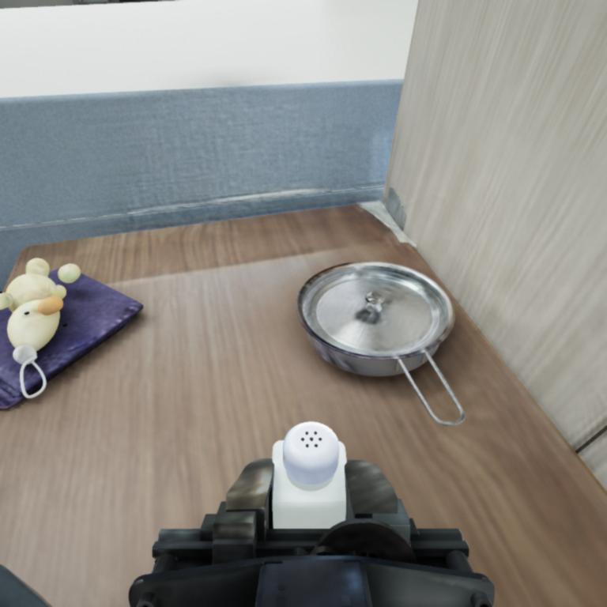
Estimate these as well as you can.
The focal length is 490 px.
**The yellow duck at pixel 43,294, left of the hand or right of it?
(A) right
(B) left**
B

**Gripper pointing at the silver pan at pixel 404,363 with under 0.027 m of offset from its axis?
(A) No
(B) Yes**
A

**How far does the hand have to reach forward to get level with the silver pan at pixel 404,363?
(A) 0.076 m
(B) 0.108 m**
B

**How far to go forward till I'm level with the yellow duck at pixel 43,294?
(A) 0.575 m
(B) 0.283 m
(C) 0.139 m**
C

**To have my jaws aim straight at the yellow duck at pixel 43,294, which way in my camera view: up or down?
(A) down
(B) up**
B

